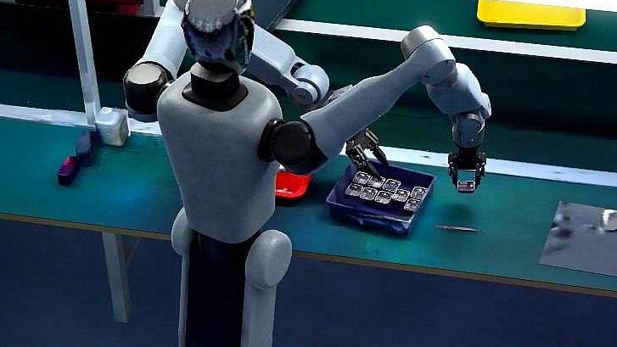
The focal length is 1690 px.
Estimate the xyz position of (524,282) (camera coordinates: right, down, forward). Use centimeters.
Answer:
(52.2, 26.2, 407.2)

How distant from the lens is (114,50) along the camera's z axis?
4856mm

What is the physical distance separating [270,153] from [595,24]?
153.0 cm

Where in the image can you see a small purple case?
(72, 164)

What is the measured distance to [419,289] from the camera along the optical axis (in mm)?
5120

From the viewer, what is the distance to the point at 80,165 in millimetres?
4442

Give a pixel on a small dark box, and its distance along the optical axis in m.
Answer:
[85, 148], 4.418 m

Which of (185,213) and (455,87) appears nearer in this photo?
(455,87)

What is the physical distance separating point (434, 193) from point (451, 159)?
0.695ft

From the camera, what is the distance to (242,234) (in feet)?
12.787

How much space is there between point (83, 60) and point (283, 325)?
1.084 metres

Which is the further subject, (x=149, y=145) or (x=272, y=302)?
(x=149, y=145)

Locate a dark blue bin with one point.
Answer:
[379,215]

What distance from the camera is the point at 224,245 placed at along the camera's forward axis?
3.949 meters

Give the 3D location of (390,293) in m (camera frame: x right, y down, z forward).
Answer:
(0.249, 0.362, 5.113)

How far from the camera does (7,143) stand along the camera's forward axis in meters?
4.540

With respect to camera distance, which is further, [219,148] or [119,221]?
[119,221]

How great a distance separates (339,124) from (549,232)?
0.795m

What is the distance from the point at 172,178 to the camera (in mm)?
4404

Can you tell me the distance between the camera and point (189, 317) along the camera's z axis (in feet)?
13.522
